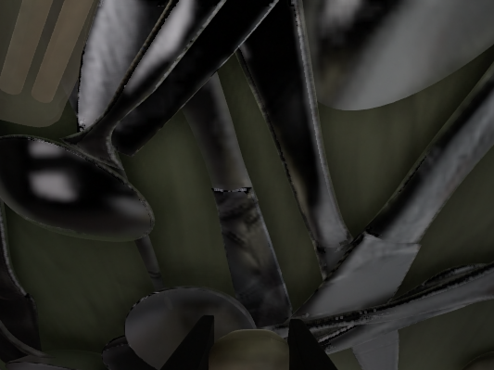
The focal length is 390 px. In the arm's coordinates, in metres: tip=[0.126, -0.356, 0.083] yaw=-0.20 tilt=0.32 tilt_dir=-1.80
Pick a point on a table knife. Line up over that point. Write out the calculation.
Table knife: pixel (400, 235)
Going straight down, the gripper lands at: (254, 259)
Offset right in the image ~ 0.040 m
Offset up in the image ~ 0.017 m
Image right, in the arm's axes = (cos(yaw), sin(yaw)) = (cos(-0.20), sin(-0.20)) = (0.980, -0.199)
Image up, in the arm's axes = (-sin(yaw), cos(yaw)) = (0.199, 0.980)
Move = offset right * image right + offset up * image up = 0.040 * (0.980, -0.199) + 0.017 * (0.199, 0.980) = (0.043, 0.009) m
Target = tip + move = (0.126, -0.356) + (0.043, 0.009) = (0.169, -0.347) m
Distance to move = sqrt(0.043**2 + 0.009**2) = 0.044 m
Lined up to begin with (within 0.02 m)? 0.044 >= 0.02, so no
